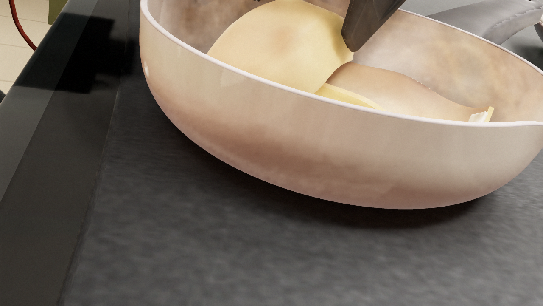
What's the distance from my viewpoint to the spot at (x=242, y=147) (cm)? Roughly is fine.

14 centimetres

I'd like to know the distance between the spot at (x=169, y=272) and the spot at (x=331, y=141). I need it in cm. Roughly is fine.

4 centimetres

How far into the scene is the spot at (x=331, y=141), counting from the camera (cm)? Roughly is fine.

13 centimetres

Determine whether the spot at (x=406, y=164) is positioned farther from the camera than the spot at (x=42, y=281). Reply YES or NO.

YES

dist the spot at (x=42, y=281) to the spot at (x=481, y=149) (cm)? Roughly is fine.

9 centimetres

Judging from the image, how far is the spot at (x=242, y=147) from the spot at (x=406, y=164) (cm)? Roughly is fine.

3 centimetres

